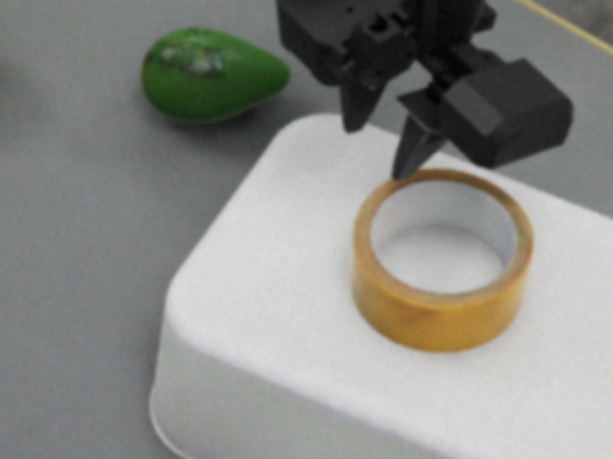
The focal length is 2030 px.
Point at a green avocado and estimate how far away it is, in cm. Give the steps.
Location: (174, 82)
Edges: (140, 74), (289, 74)
Size in the image = 289 - 140 = 149 px
Physical size ≈ 9.1 cm
Distance from the camera = focal length · physical size / size in the image = 2030 · 9.1 / 149 = 124.0 cm
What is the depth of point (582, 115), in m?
1.316
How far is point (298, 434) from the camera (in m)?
1.059
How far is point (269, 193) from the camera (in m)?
1.122
